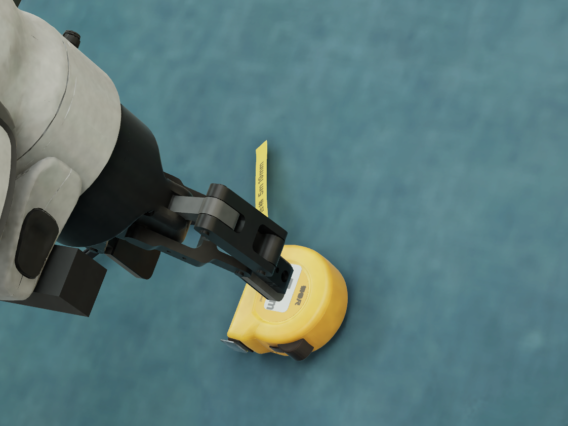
closer to camera (the point at (31, 226) vs the point at (252, 301)): The point at (31, 226).
the point at (265, 314) camera distance: 1200 millimeters.
point-to-point distance the point at (254, 245)–the point at (265, 314): 154 millimeters.
the point at (287, 331) ↔ the point at (252, 301) distance: 33 millimeters.
lens-to-point at (82, 227) distance: 1006 millimeters.
camera depth of the point at (287, 331): 1187 millimeters.
the point at (254, 245) camera depth: 1053 millimeters.
